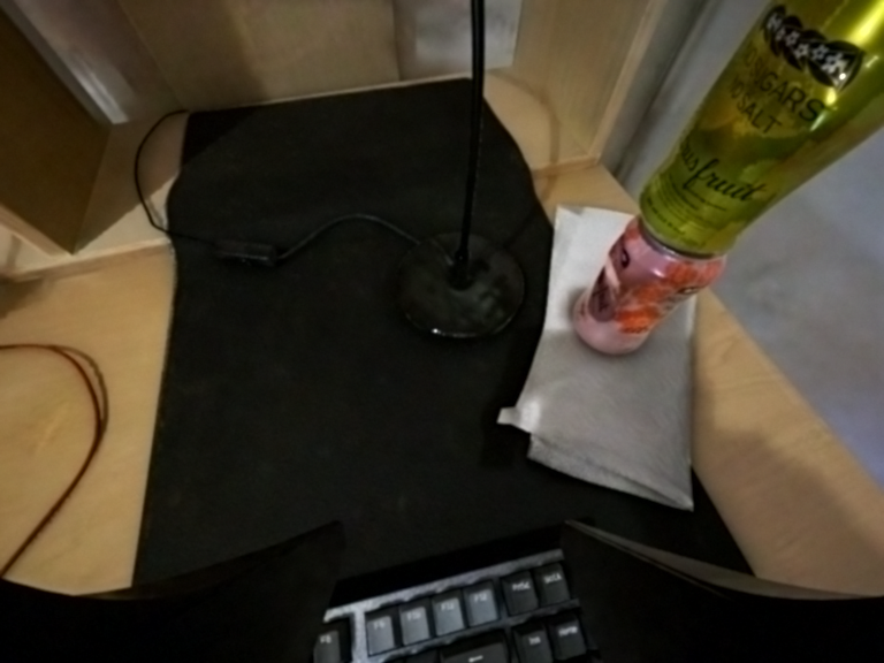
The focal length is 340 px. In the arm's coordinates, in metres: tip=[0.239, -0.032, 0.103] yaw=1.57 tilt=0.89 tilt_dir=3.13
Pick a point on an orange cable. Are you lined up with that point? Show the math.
Orange cable: pixel (2, 572)
Going straight down, the gripper lands at: (445, 526)
Offset right in the image ≈ -0.295 m
Offset up in the image ≈ -0.025 m
Image right, in the arm's axes = (cos(yaw), sin(yaw)) = (cos(1.57), sin(1.57)) = (0.001, 1.000)
Image up, in the arm's axes = (-sin(yaw), cos(yaw)) = (-1.000, 0.001)
Move = offset right × image right + offset up × image up = -0.295 × (0.001, 1.000) + (-0.025) × (-1.000, 0.001) = (0.025, -0.295) m
New position = tip + move = (0.239, -0.032) + (0.025, -0.295) = (0.264, -0.327) m
Distance to move = √(0.025² + (-0.295)²) = 0.296 m
Lined up (within 0.02 m)? 0.296 ≥ 0.02, so no
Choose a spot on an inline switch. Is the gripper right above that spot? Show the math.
Inline switch: pixel (256, 251)
Going straight down, the gripper lands at: (445, 526)
Offset right in the image ≈ -0.185 m
Offset up in the image ≈ 0.237 m
Image right, in the arm's axes = (cos(yaw), sin(yaw)) = (cos(1.57), sin(1.57)) = (0.001, 1.000)
Image up, in the arm's axes = (-sin(yaw), cos(yaw)) = (-1.000, 0.001)
Move = offset right × image right + offset up × image up = -0.185 × (0.001, 1.000) + 0.237 × (-1.000, 0.001) = (-0.237, -0.185) m
New position = tip + move = (0.239, -0.032) + (-0.237, -0.185) = (0.002, -0.217) m
Distance to move = √((-0.237)² + (-0.185)²) = 0.301 m
Lined up (within 0.02 m)? 0.301 ≥ 0.02, so no
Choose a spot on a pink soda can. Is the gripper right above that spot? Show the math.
Pink soda can: pixel (639, 268)
Going straight down, the gripper lands at: (445, 526)
Offset right in the image ≈ 0.126 m
Offset up in the image ≈ 0.147 m
Image right, in the arm's axes = (cos(yaw), sin(yaw)) = (cos(1.57), sin(1.57)) = (0.001, 1.000)
Image up, in the arm's axes = (-sin(yaw), cos(yaw)) = (-1.000, 0.001)
Move = offset right × image right + offset up × image up = 0.126 × (0.001, 1.000) + 0.147 × (-1.000, 0.001) = (-0.147, 0.126) m
New position = tip + move = (0.239, -0.032) + (-0.147, 0.126) = (0.092, 0.094) m
Distance to move = √((-0.147)² + 0.126²) = 0.194 m
Lined up (within 0.02 m)? 0.194 ≥ 0.02, so no
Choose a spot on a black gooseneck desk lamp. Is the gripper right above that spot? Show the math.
Black gooseneck desk lamp: pixel (471, 275)
Going straight down, the gripper lands at: (445, 526)
Offset right in the image ≈ 0.026 m
Offset up in the image ≈ 0.209 m
Image right, in the arm's axes = (cos(yaw), sin(yaw)) = (cos(1.57), sin(1.57)) = (0.001, 1.000)
Image up, in the arm's axes = (-sin(yaw), cos(yaw)) = (-1.000, 0.001)
Move = offset right × image right + offset up × image up = 0.026 × (0.001, 1.000) + 0.209 × (-1.000, 0.001) = (-0.209, 0.026) m
New position = tip + move = (0.239, -0.032) + (-0.209, 0.026) = (0.030, -0.006) m
Distance to move = √((-0.209)² + 0.026²) = 0.211 m
Lined up (within 0.02 m)? 0.211 ≥ 0.02, so no
